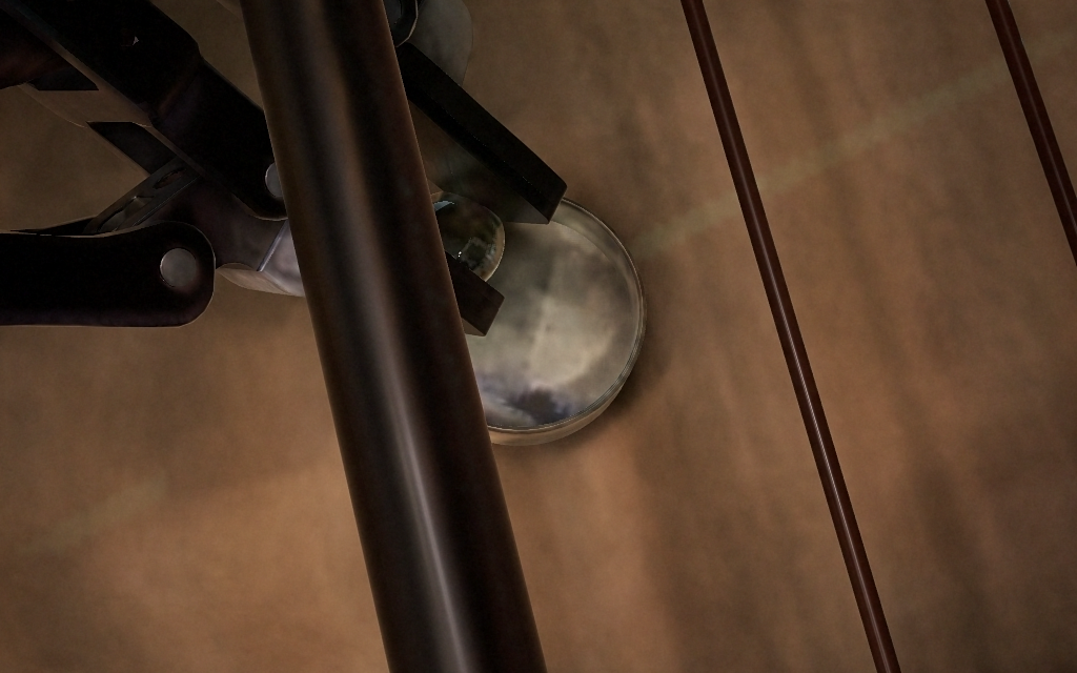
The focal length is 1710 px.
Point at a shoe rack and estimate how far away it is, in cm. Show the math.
Pixel: (408, 449)
Endpoints: (318, 354), (461, 319)
Apparent size = sqrt((461 - 318)**2 + (354 - 319)**2) = 147 px
Actual size ~ 1.4 cm
Depth = focal length * actual size / apparent size = 1710 * 1.4 / 147 = 16.3 cm
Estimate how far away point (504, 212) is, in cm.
27.5
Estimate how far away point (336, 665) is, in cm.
29.6
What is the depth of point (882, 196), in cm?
32.2
